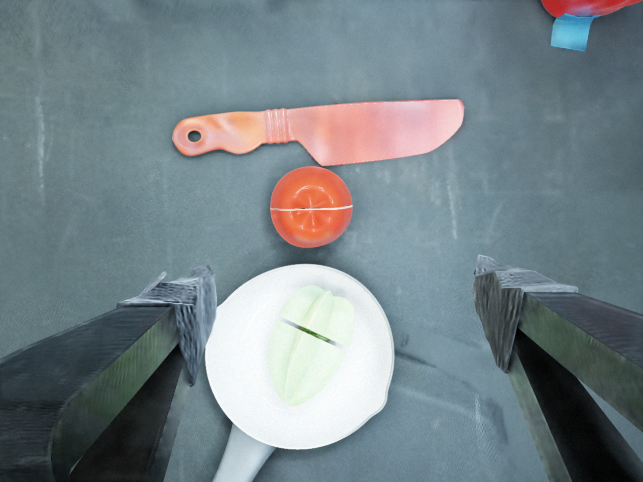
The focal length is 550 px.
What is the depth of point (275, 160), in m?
0.38
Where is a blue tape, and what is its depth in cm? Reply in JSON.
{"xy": [574, 33], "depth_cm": 37.9}
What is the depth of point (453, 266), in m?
0.38
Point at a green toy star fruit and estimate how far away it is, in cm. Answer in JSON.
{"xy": [337, 316], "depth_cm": 35.3}
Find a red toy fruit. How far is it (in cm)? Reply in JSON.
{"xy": [315, 180], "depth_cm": 33.4}
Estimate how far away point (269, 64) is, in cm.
38.0
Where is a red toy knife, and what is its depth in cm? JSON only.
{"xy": [332, 127], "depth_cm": 37.6}
